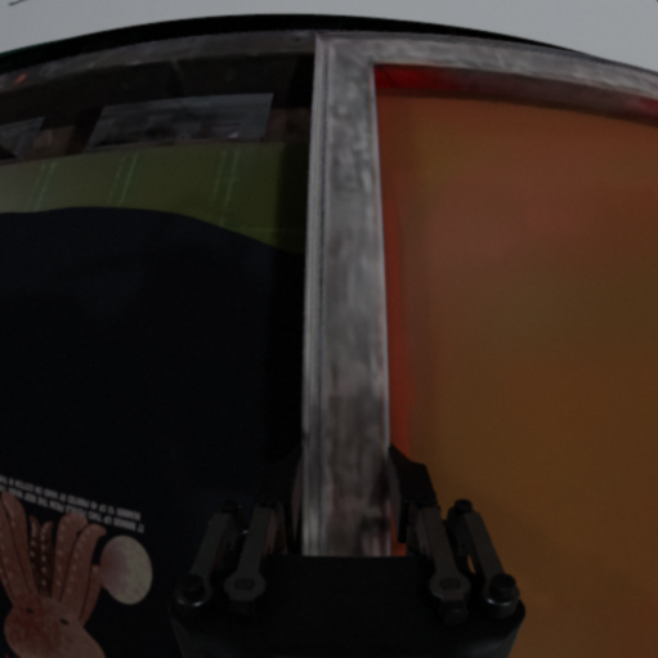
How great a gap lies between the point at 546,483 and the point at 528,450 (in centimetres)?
2.1

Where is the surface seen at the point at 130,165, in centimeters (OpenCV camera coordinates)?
(-18.5, -15.0, 37.6)

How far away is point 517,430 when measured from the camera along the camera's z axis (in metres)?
0.221

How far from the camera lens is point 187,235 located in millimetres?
348

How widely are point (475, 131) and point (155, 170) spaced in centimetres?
27.4

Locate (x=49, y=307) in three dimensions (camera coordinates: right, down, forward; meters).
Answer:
(-0.237, -0.017, 0.336)

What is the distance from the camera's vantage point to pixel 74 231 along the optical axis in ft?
1.165

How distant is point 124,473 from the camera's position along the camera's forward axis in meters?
0.296

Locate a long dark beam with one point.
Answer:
(66, 81)

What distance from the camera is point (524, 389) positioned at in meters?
0.227

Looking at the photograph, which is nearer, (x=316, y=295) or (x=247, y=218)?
(x=316, y=295)

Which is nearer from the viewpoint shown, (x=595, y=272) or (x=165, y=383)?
(x=595, y=272)

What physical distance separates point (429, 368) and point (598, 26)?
46.1 centimetres

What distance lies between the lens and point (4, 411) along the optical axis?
311 mm

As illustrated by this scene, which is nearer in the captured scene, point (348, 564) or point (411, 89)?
point (348, 564)

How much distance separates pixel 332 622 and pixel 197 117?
1.783 metres

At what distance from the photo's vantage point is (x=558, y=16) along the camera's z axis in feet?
1.219

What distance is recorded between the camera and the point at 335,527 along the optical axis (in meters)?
0.191
